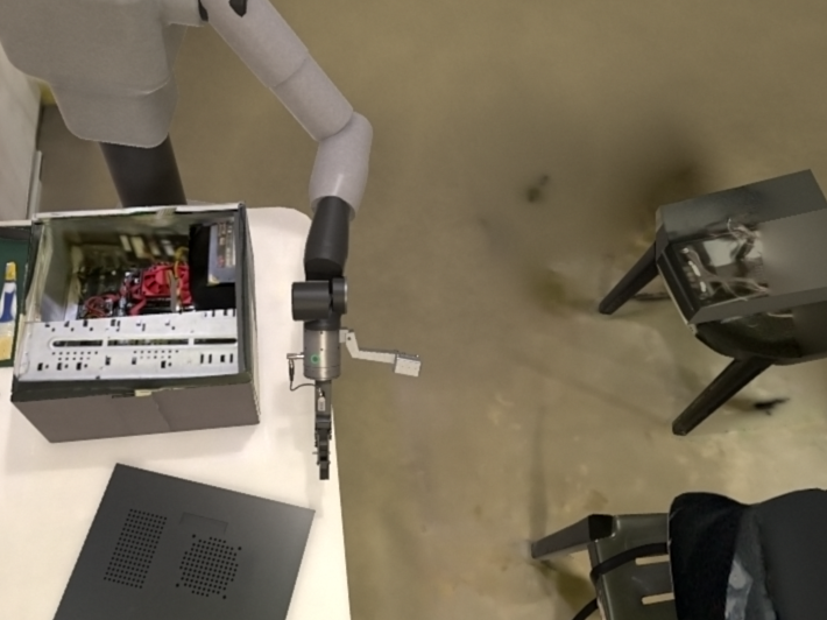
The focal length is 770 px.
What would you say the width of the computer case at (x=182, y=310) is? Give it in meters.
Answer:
0.4m.
